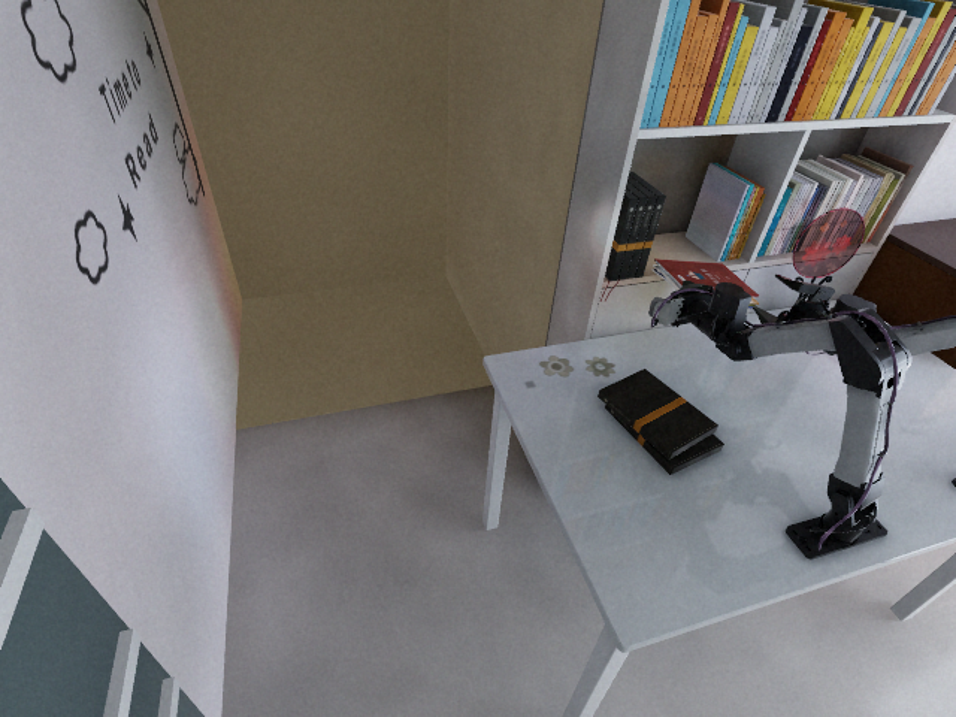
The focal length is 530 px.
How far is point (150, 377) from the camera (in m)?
1.275
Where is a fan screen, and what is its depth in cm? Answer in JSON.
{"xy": [847, 226], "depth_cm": 145.8}
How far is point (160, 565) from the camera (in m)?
1.155
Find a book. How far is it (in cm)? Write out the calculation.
Position in the image: (650, 408)
Edges: (621, 379), (694, 443)
Apparent span = √((694 − 621)² + (443 − 379)²) = 97 px
Real span ≈ 23.1 cm
Depth = focal length × real span / apparent span = 530 × 23.1 / 97 = 126.2 cm
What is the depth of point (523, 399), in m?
1.317
